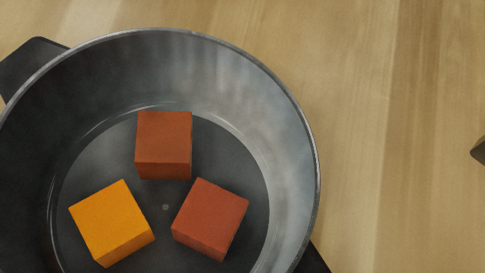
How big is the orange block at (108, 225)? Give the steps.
Real size ≈ 2.5 cm
Edge pixels: (84, 239), (140, 209)
Size in pixels = √((140 − 84)² + (239 − 209)²) = 64 px
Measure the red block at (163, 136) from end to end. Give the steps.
Real size ≈ 3.4 cm
Edge pixels: (162, 179), (164, 110)
Size in pixels = √((164 − 162)² + (179 − 110)²) = 69 px
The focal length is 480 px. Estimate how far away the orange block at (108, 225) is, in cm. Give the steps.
Distance from the camera = focal length × real size ÷ size in pixels = 480 × 2.5 ÷ 64 = 18.8 cm
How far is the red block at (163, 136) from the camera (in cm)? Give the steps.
Distance from the camera = focal length × real size ÷ size in pixels = 480 × 3.4 ÷ 69 = 23.7 cm
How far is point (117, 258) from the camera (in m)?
0.212
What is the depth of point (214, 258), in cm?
21.9
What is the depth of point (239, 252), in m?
0.224
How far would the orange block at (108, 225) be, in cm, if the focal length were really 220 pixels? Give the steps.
Distance from the camera = focal length × real size ÷ size in pixels = 220 × 2.5 ÷ 64 = 8.6 cm
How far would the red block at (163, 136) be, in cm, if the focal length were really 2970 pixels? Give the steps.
Distance from the camera = focal length × real size ÷ size in pixels = 2970 × 3.4 ÷ 69 = 146.3 cm
